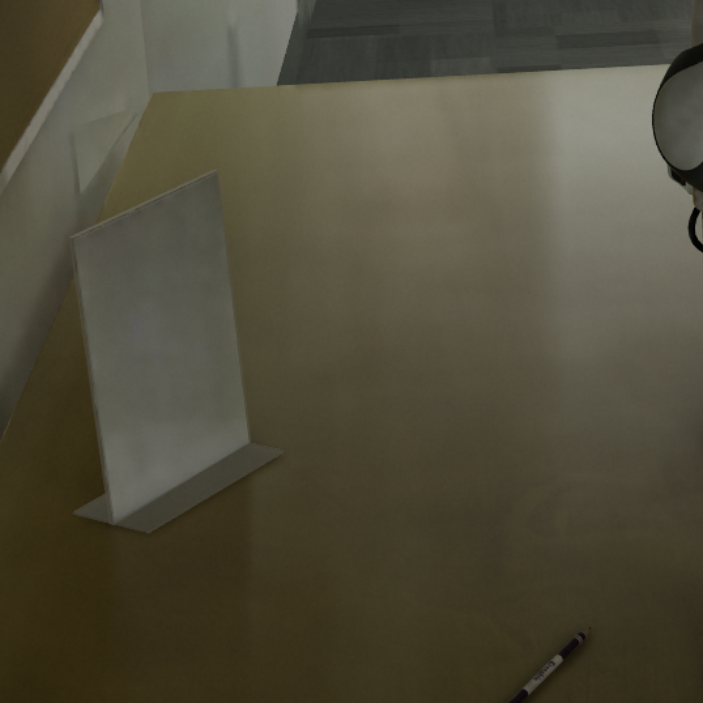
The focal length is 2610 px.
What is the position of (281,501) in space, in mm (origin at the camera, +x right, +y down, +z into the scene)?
(-65, 138, 2418)

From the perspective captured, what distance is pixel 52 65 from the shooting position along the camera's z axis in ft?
10.410

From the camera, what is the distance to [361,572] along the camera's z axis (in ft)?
7.432

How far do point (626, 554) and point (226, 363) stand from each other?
460mm

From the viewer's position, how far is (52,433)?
2608 millimetres

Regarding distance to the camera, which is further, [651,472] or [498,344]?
[498,344]

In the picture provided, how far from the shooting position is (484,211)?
318.3cm

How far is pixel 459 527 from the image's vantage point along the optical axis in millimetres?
2339

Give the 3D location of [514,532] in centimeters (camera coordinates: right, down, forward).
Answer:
(14.5, 16.1, 232.2)

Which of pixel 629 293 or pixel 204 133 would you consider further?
pixel 204 133

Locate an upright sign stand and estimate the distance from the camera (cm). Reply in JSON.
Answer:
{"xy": [175, 435], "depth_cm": 245.1}

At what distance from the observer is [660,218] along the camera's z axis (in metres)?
3.113

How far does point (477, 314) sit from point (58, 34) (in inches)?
27.99

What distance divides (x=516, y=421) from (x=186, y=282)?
0.364 metres

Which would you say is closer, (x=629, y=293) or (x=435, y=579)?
(x=435, y=579)

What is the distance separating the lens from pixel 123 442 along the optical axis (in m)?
2.390

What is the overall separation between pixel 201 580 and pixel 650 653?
16.28 inches

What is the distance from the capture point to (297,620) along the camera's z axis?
218.9cm
